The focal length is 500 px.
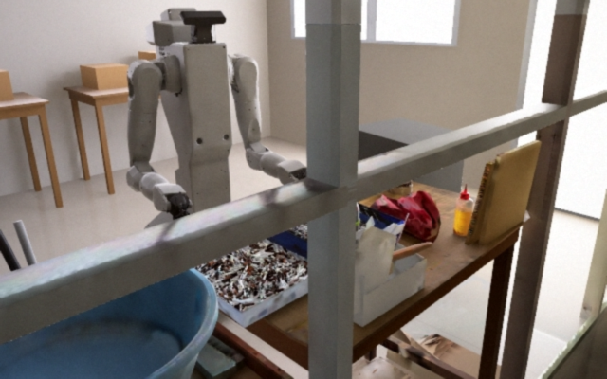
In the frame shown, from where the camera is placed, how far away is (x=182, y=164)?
2.217 meters

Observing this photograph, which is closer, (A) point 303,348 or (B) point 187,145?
(A) point 303,348

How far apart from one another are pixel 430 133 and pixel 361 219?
1.563 meters

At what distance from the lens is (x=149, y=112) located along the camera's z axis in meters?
2.017

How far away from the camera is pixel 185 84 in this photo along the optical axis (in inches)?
78.16

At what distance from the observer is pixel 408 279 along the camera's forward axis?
1.041 metres

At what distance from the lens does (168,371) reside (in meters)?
0.646

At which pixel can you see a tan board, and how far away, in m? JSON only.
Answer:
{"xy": [515, 172], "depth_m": 1.282}

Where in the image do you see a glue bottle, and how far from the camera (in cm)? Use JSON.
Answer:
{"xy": [462, 201], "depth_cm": 131.4}

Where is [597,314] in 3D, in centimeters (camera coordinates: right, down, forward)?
(134.5, 56.9, 227.3)

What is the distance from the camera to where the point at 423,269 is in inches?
42.36

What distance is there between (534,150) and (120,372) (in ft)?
3.682

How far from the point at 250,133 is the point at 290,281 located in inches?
54.06

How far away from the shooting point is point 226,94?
2.069 m

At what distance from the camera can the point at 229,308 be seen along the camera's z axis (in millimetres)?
977

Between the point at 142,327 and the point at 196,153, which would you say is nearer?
the point at 142,327

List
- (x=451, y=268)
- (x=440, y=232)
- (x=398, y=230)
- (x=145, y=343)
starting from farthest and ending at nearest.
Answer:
(x=440, y=232)
(x=451, y=268)
(x=398, y=230)
(x=145, y=343)

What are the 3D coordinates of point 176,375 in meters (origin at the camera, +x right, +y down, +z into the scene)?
(-0.177, 0.261, 0.698)

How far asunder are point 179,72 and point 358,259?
1371mm
